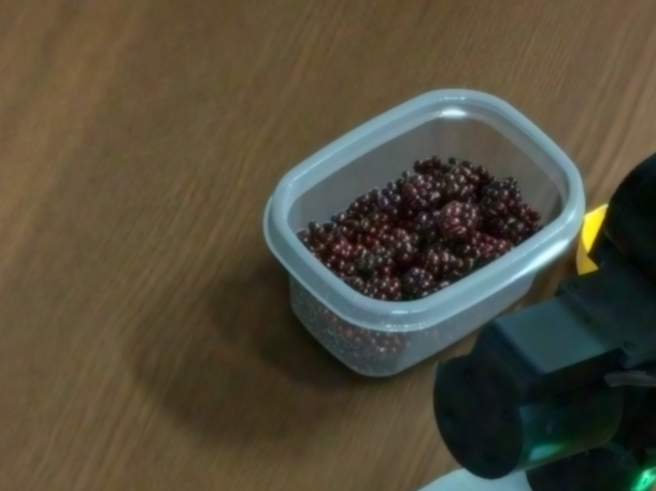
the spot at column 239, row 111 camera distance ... 2.49 meters
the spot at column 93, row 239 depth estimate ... 2.42 meters
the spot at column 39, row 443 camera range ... 2.33 meters
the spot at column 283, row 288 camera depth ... 2.41 meters
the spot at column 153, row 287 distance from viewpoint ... 2.40 meters
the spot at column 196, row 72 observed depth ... 2.51 meters
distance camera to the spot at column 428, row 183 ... 2.41 meters
